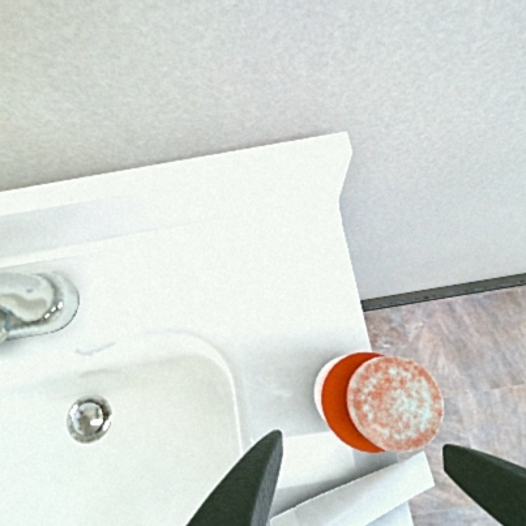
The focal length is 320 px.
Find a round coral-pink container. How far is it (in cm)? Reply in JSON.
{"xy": [409, 400], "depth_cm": 17.5}
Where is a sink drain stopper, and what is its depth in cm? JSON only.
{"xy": [92, 411], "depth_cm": 38.6}
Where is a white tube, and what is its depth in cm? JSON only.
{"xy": [364, 497], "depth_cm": 21.2}
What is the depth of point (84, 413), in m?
0.386
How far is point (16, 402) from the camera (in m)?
0.394
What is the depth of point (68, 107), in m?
0.187
